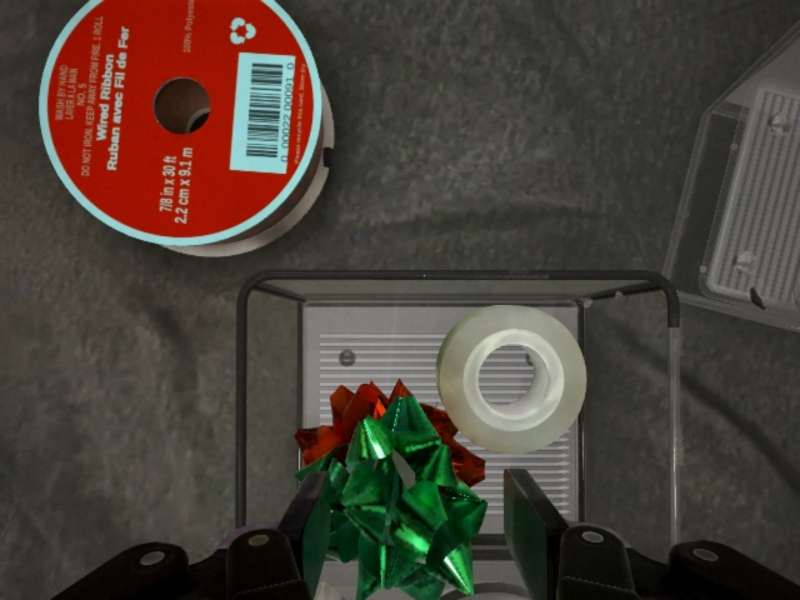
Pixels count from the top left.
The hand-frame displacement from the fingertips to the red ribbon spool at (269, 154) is 52 mm to the left, 114 mm up and 17 mm forward.
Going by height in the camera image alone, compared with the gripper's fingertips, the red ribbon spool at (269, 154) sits higher.
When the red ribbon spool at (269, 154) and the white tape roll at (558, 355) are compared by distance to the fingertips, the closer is the white tape roll.
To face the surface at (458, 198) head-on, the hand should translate 18 mm to the right and 103 mm up.
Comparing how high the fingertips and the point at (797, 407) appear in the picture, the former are lower.
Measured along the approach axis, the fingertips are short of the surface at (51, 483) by 41 mm.
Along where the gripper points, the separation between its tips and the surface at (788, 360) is 45 mm.
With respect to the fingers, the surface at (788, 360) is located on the right.
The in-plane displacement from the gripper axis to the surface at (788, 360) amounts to 156 mm to the right and 37 mm up.
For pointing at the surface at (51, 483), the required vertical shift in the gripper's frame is down.
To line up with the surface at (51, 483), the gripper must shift left.
